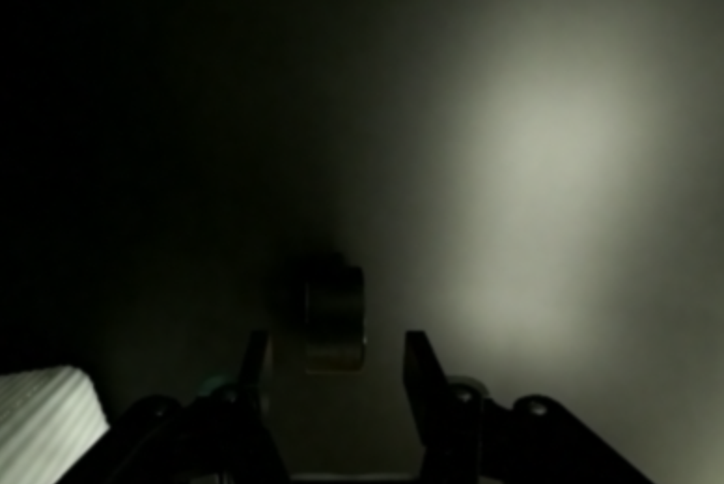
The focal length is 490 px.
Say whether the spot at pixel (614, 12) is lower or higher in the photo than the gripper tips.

Higher

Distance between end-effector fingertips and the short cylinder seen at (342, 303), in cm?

About 2.3 cm

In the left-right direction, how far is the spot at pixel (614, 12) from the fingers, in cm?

Right by 11.5 cm

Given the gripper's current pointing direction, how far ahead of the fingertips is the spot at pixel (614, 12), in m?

About 0.066 m

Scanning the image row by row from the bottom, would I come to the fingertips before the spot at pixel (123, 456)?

No

